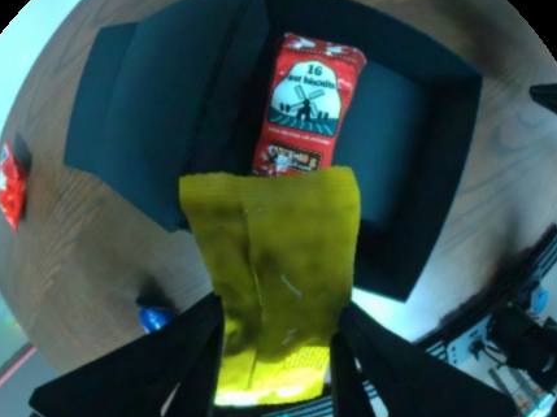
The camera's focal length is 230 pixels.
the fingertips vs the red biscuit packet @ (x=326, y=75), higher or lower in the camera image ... lower
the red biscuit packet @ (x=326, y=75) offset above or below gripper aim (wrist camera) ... 11 cm up
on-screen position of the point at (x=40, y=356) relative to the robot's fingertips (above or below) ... below
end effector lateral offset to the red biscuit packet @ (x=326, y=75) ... 3 cm to the right
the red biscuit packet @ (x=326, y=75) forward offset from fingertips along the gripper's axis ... 10 cm
